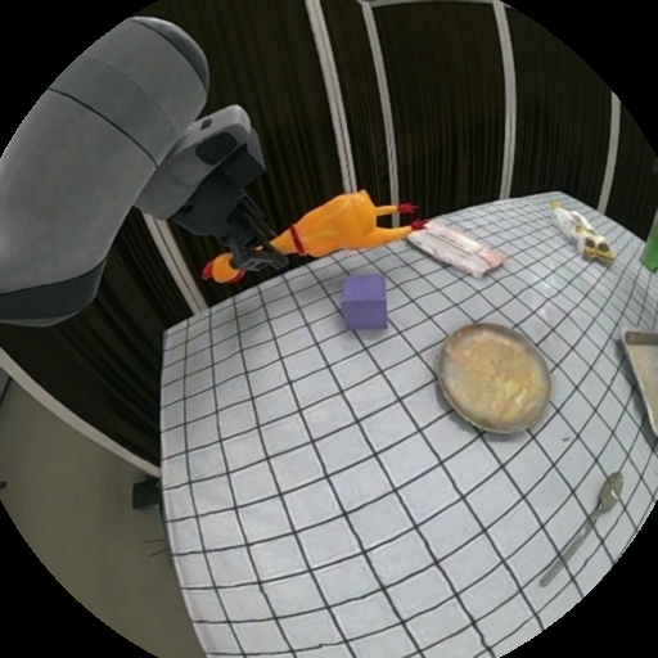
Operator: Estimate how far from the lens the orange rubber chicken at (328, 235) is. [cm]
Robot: 30.1 cm
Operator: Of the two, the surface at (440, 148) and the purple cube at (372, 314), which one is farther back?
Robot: the surface at (440, 148)
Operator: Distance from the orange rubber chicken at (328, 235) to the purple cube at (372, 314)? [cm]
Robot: 11.1 cm
